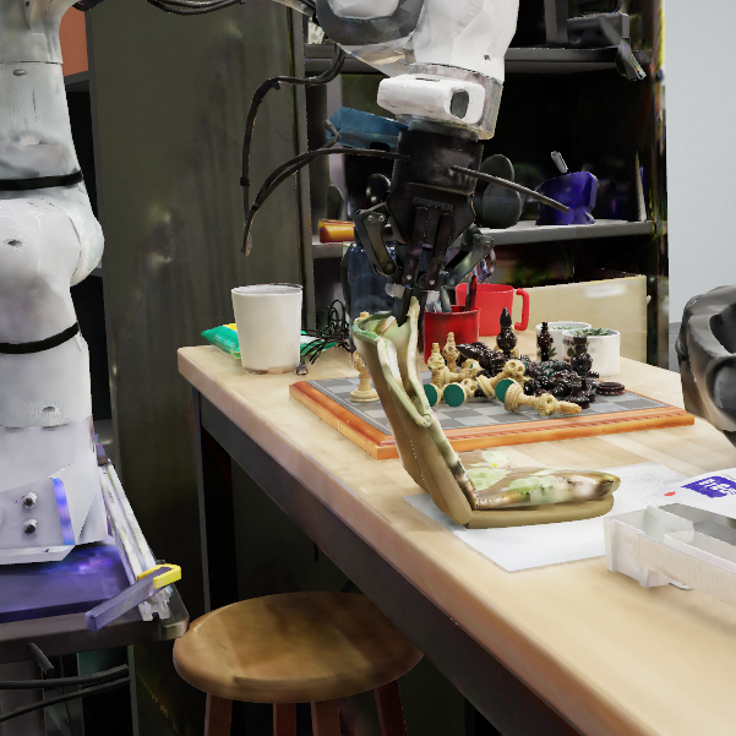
Using depth, how far is the stool @ (284, 672) from the white cup @ (257, 327)?
(A) 1.09 m
(B) 0.52 m

B

Which one's further back, the spot at (90, 268) or the spot at (323, 82)?
(A) the spot at (90, 268)
(B) the spot at (323, 82)

A

Estimate the camera's range to the spot at (410, 398).
(A) 1.60 m
(B) 0.66 m
(C) 1.03 m

C

Depth to the white cup @ (257, 327), please.
(A) 2.74 m
(B) 1.78 m
(C) 1.15 m

B

Next: the spot at (350, 366) or the stool @ (284, 672), which is closer to the camera?
(A) the stool @ (284, 672)
(B) the spot at (350, 366)

A

I'm trying to tell which is farther from the camera, the spot at (345, 380) or the spot at (637, 453).
(A) the spot at (637, 453)
(B) the spot at (345, 380)

B

Looking at this photo, what's the depth of the spot at (465, 180)?
(A) 1.50 m
(B) 1.06 m

B

